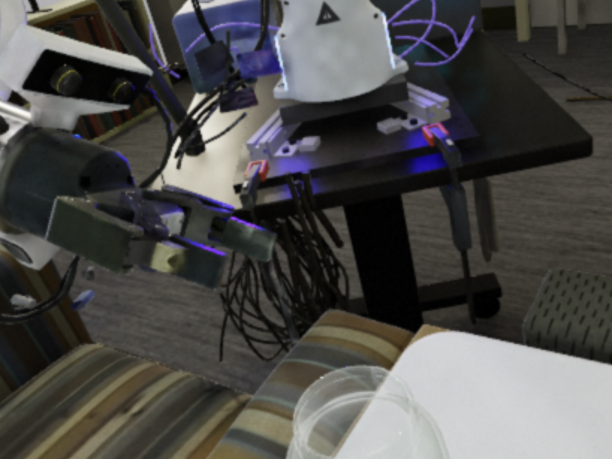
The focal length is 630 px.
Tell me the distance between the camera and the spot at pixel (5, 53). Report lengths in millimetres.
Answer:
382 mm
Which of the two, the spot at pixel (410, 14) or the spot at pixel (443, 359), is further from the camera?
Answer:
the spot at pixel (410, 14)
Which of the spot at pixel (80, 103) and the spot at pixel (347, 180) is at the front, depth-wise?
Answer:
the spot at pixel (80, 103)
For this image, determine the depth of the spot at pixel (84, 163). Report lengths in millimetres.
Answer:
413 mm
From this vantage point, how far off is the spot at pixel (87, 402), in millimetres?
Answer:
988 mm
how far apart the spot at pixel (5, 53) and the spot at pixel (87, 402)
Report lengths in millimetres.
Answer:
725 mm
